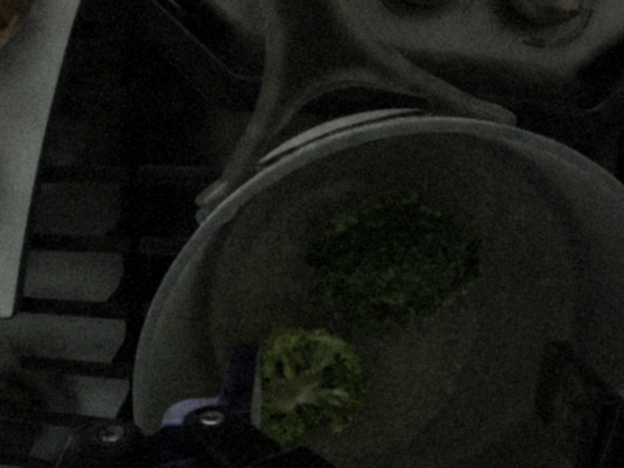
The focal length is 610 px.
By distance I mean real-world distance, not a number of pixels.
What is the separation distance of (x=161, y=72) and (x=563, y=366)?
0.237m

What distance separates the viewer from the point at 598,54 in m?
0.293

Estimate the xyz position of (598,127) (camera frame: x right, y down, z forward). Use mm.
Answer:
(139, -55, 273)

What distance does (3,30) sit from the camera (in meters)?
0.226

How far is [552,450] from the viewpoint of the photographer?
10.45 inches

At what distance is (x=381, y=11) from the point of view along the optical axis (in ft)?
0.950

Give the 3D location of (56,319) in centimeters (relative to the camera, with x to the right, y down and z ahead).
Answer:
(-16.5, 5.3, 36.7)

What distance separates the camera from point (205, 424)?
10.8cm

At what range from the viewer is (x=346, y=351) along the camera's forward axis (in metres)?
0.267

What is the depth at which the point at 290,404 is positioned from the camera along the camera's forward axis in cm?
25.1

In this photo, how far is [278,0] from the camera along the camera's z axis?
6.34 inches

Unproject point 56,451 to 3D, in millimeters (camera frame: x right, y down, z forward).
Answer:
(-182, 151, 385)

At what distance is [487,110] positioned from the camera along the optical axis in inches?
6.83
